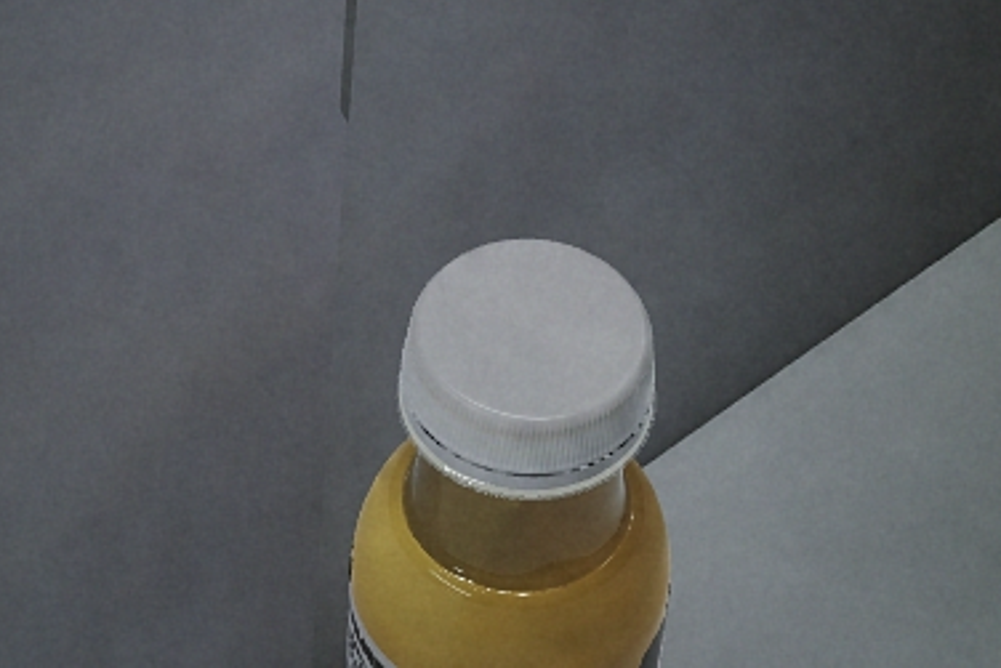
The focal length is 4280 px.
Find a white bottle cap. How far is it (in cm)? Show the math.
Position in the image: (520, 326)
Endpoints: (402, 364), (654, 364)
Apparent span = 654 − 402 = 252 px
Physical span ≈ 3.9 cm
Distance = focal length × physical span ÷ apparent span = 4280 × 3.9 ÷ 252 = 66.2 cm
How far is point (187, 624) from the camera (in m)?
0.78
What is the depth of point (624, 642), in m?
0.69
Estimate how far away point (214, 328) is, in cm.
71.5
